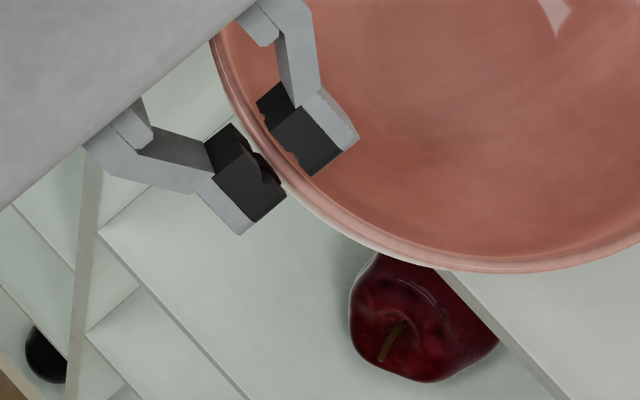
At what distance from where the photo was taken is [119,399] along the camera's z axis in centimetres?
153.1

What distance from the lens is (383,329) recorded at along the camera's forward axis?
3.008 ft

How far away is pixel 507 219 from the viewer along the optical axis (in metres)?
0.539

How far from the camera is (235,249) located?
95.2 centimetres

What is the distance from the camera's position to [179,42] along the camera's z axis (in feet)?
1.456

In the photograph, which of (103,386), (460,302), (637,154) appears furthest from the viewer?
(103,386)

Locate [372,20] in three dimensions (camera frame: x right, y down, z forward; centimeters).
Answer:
(1.4, -4.9, 56.0)

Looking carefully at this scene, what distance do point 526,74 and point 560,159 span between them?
0.027 m

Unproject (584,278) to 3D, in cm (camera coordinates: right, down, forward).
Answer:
(7.6, 2.3, 59.3)

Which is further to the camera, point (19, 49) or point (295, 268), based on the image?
point (295, 268)

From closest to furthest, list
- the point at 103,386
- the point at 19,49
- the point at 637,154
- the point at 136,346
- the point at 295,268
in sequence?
the point at 19,49
the point at 637,154
the point at 295,268
the point at 136,346
the point at 103,386

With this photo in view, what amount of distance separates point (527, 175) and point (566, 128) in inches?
0.69

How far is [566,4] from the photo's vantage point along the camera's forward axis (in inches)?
22.16

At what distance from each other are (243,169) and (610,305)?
16.2 centimetres

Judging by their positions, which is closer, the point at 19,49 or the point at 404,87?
the point at 19,49

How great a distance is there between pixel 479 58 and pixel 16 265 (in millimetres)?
781

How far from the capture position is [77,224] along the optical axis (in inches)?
42.05

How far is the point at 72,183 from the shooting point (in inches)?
42.26

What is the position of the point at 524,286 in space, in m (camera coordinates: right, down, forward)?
(0.058, 0.025, 0.590)

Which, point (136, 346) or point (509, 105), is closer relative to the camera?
point (509, 105)

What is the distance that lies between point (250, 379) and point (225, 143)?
0.469m

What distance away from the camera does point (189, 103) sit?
0.869 meters

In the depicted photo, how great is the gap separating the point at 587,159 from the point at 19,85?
173mm
